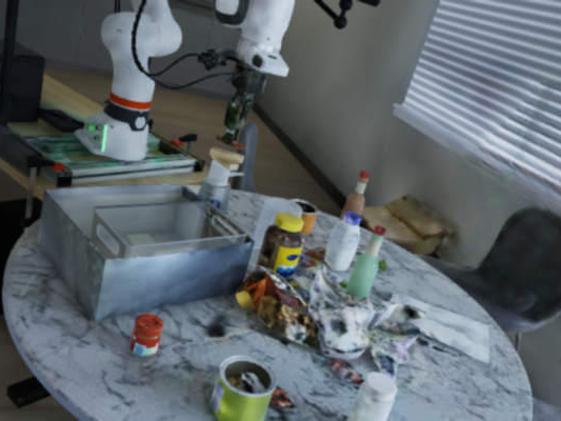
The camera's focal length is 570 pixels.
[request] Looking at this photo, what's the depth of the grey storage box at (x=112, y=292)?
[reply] 0.93m
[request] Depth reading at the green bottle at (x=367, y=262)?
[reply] 1.18m
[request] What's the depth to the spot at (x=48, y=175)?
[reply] 1.43m
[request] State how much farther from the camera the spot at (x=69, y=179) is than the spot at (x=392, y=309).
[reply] 0.27m
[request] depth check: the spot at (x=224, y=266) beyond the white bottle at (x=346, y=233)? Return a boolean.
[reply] false
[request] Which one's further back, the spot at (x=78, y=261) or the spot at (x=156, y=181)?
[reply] the spot at (x=156, y=181)
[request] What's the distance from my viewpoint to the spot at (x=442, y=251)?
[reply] 2.89m
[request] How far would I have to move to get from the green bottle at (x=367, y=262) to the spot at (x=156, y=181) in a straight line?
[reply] 0.72m
